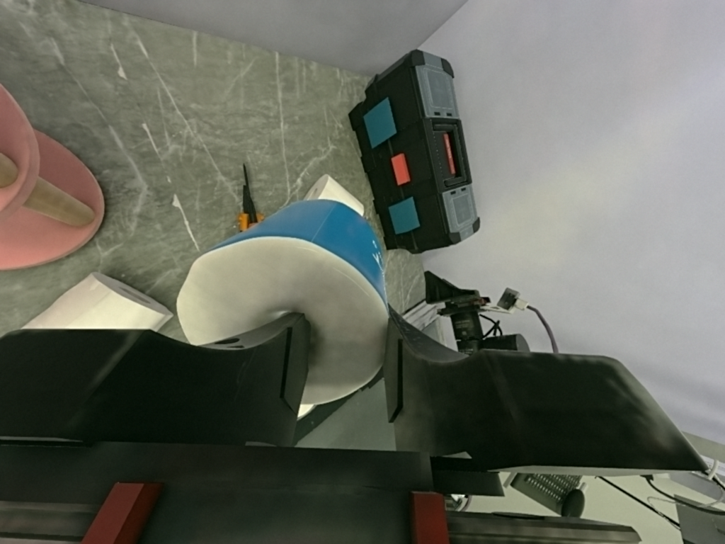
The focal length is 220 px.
**Question:** What's the z-distance of the paper towel roll at <243, 278> from the camera in cm? Format: JSON
**Answer:** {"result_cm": 9.9}

**Question:** Pick the nearer of the spot at <621, 289> and the spot at <109, 221>. Format: JSON
**Answer:** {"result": "spot at <109, 221>"}

**Question:** Relative to the camera, is the spot at <35, 495> nearer than the black toolbox at <406, 183>? Format: JSON
**Answer:** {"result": true}

**Question:** How much greater is the camera distance to the spot at <381, 51> than to the spot at <658, 246> in cm? Format: JSON
**Answer:** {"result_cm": 12.3}

